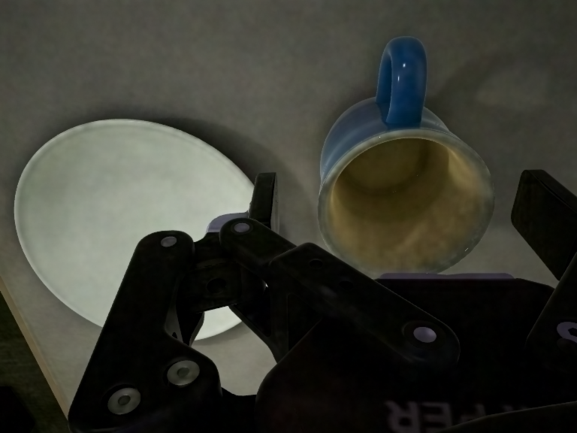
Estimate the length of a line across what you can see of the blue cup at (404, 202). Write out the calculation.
Physical size ≈ 7.6 cm
Opposite edges: (353, 105), (440, 271)
Size in the image = √((440 − 353)² + (271 − 105)²) = 187 px
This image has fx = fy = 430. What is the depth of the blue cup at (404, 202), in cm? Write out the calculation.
Distance = focal length × physical size ÷ size in the image = 430 × 7.6 ÷ 187 = 17.5 cm
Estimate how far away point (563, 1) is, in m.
0.181
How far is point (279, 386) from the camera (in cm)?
7.4
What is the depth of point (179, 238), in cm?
11.2
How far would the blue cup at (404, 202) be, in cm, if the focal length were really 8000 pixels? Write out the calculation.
Distance = focal length × physical size ÷ size in the image = 8000 × 7.6 ÷ 187 = 325.1 cm
